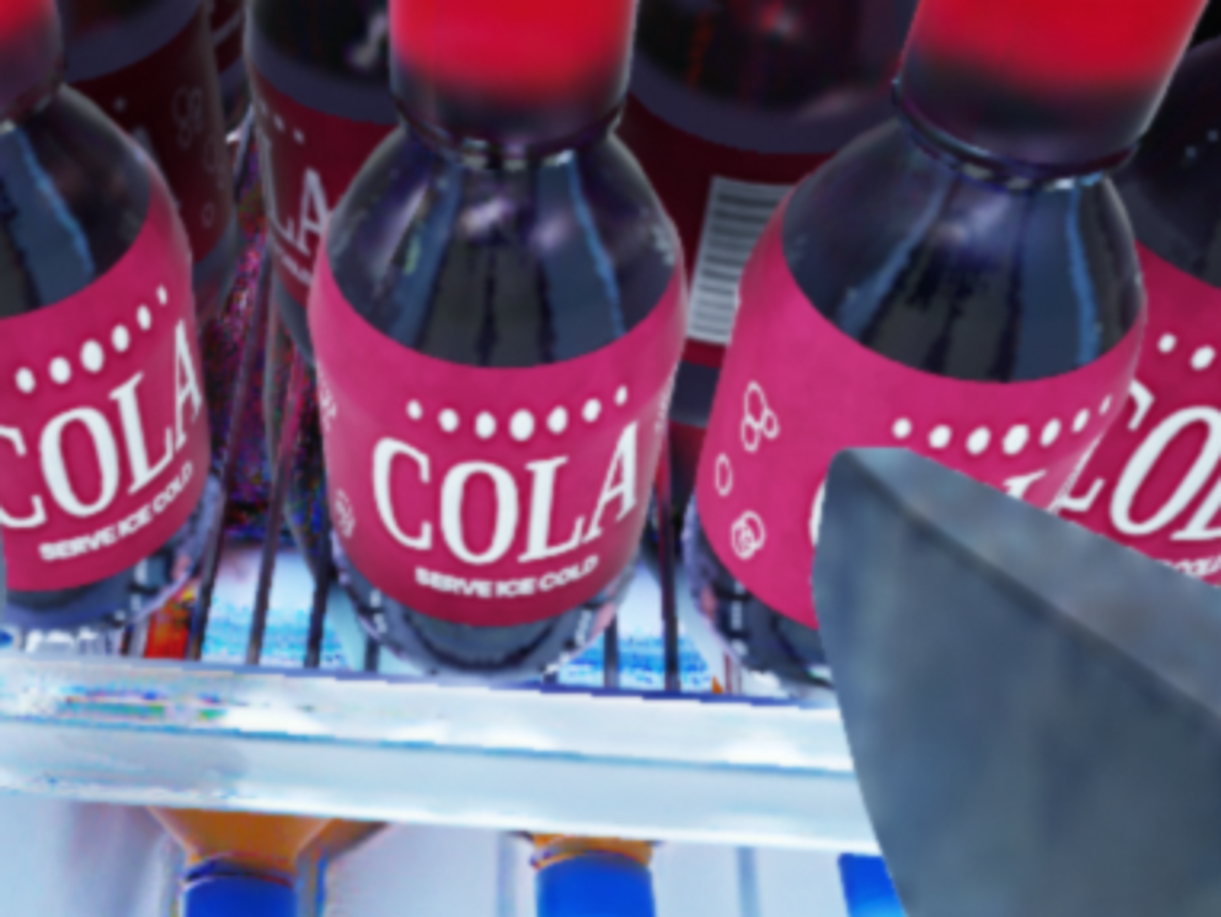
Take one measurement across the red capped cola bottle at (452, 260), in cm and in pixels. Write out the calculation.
Physical size ≈ 4.7 cm
Edges: (317, 260), (683, 260)
Apparent size = 683 - 317 = 366 px
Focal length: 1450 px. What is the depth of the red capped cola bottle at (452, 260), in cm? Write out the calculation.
Distance = focal length · physical size / apparent size = 1450 · 4.7 / 366 = 18.6 cm
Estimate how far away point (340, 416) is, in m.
0.20
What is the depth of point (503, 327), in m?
0.17
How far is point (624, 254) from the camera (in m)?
0.17
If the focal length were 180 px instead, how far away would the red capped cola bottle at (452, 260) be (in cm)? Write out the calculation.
Distance = focal length · physical size / apparent size = 180 · 4.7 / 366 = 2.3 cm
